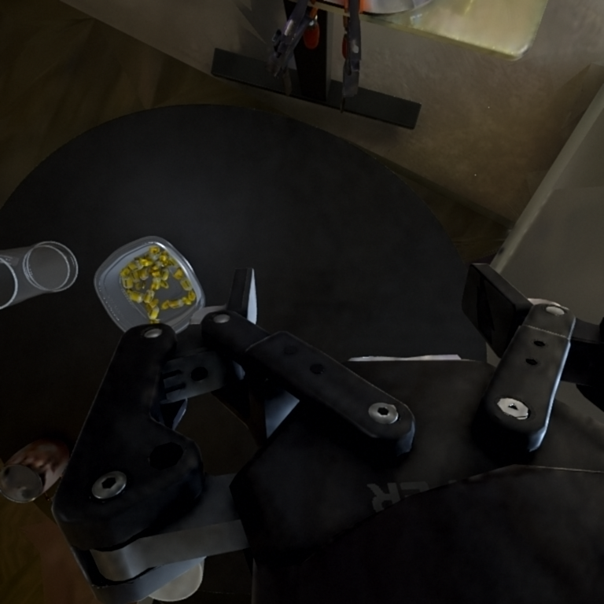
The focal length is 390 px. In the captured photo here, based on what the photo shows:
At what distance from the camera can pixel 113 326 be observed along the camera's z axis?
77.1 cm

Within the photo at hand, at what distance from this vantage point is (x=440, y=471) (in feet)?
0.23

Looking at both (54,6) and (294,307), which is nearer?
(294,307)

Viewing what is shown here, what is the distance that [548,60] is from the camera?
127.6cm

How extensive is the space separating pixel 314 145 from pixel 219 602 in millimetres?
1448

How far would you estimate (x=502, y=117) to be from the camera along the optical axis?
4.337 feet

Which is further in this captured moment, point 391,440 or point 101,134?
point 101,134

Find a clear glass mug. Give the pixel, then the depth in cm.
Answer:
[51,259], 68.2 cm

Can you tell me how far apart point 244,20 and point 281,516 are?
5.121ft

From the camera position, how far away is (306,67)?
0.99 metres

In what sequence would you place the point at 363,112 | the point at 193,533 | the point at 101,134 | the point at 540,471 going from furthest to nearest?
1. the point at 363,112
2. the point at 101,134
3. the point at 193,533
4. the point at 540,471

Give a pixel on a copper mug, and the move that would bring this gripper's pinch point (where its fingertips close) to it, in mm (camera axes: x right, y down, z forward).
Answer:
(31, 461), offset (-544, 318, 579)

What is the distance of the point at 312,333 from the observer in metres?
0.76

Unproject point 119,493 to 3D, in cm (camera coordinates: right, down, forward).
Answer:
(-3.0, 3.1, 6.4)

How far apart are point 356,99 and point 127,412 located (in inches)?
53.71

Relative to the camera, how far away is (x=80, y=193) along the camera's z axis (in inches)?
27.90

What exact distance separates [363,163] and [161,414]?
657 millimetres

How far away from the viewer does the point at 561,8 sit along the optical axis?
48.77 inches

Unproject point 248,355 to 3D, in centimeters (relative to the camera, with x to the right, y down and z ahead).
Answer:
(-1.3, 1.3, 9.5)
